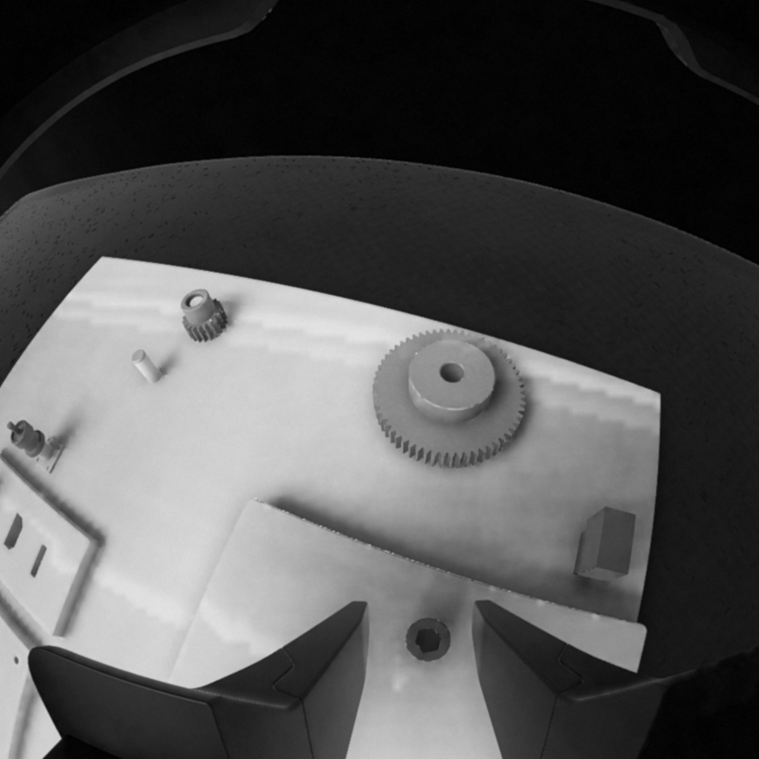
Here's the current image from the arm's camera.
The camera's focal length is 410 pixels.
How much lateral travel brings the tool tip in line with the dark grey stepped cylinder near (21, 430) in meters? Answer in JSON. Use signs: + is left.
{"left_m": 0.191}
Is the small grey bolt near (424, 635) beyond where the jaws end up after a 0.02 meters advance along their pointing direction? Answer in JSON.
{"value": false}
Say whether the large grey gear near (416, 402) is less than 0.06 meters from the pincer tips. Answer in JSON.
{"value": false}
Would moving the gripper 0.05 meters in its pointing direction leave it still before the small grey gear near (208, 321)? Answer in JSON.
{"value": true}
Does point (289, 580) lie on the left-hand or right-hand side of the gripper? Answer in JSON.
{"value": "left"}
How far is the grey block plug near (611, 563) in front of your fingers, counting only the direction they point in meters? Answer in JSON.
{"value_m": 0.016}
